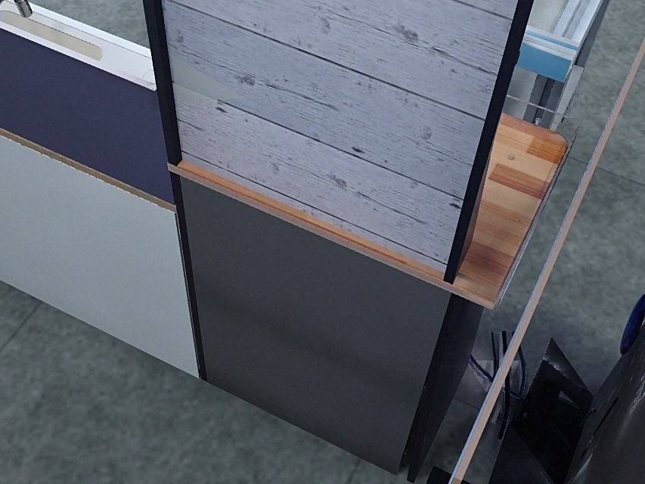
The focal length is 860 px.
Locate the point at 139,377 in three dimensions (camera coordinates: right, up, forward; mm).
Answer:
(-295, -219, 1387)

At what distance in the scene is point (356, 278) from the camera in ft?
3.167

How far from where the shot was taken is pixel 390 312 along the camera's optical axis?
98.4 centimetres

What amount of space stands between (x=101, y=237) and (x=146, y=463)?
364 millimetres

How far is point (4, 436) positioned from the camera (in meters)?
1.318

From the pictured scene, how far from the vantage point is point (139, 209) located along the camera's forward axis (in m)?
1.078

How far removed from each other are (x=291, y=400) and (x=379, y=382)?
216mm

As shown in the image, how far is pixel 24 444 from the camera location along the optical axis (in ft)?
4.305

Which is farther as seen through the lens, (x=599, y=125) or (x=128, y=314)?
(x=599, y=125)

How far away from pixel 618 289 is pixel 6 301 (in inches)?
41.97

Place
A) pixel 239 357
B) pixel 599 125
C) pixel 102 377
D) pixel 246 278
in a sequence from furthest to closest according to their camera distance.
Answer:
1. pixel 599 125
2. pixel 102 377
3. pixel 239 357
4. pixel 246 278

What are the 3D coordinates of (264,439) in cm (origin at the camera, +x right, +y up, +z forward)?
(-9.0, -30.6, 133.4)

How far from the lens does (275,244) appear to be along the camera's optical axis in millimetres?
992

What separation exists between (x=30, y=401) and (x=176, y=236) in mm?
465

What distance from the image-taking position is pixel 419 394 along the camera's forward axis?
1092mm

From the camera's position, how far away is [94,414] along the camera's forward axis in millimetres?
1347

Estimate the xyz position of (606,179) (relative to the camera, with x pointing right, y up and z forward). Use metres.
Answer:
(0.554, 0.122, 1.687)

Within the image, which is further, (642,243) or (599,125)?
(599,125)

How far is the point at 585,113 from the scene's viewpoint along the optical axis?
1.793 metres

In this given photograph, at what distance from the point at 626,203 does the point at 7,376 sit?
1157 mm

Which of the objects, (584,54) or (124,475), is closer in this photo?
(124,475)

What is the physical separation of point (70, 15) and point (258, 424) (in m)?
1.067

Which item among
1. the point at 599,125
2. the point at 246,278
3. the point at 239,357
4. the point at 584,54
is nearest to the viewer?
the point at 246,278
